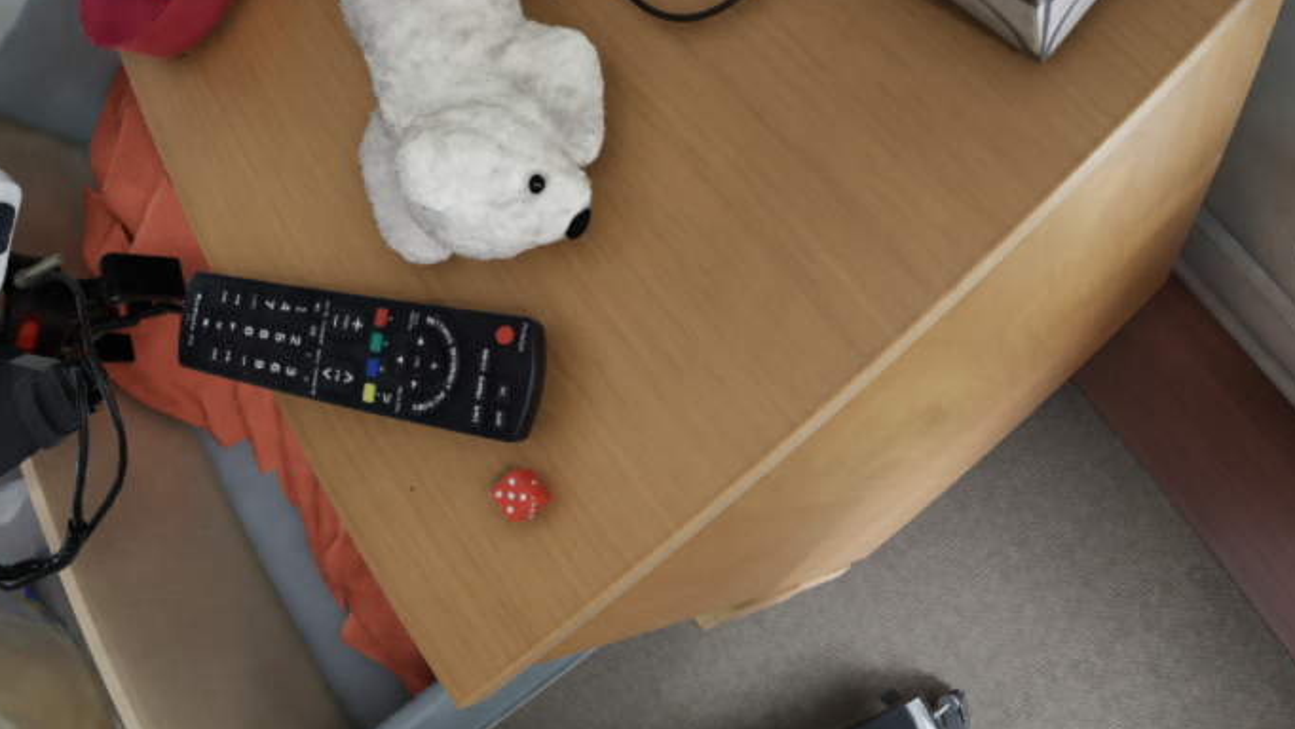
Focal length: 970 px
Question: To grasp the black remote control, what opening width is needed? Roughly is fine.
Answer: Around 2 in

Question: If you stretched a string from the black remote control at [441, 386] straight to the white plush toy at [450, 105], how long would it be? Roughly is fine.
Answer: Around 4 in

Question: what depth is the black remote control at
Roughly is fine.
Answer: Around 15 in

